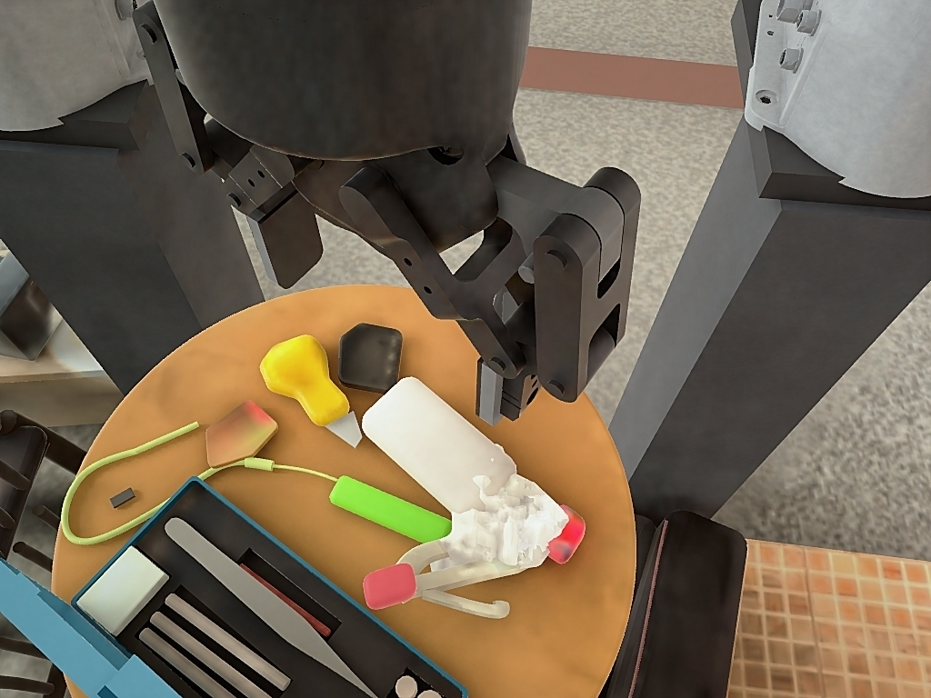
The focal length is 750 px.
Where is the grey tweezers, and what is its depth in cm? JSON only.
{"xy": [278, 620], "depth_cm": 36.0}
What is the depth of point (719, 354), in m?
0.70
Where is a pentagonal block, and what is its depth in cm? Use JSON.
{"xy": [228, 439], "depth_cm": 42.3}
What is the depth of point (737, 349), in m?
0.69
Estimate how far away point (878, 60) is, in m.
0.46
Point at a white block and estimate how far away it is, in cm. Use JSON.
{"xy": [118, 604], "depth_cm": 36.1}
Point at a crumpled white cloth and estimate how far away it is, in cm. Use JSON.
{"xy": [502, 518], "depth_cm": 39.2}
